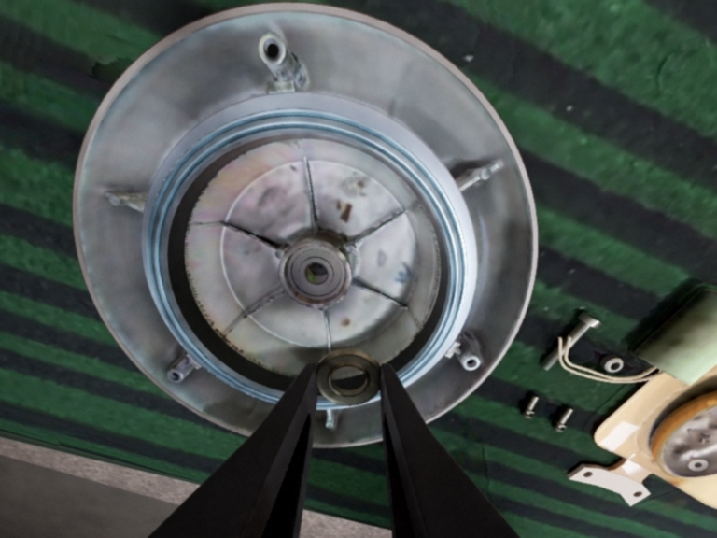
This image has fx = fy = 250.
For alignment with the pale green capacitor at (675, 350), the direction of travel is right.
The pale green capacitor at (675, 350) is at a depth of 15 cm.
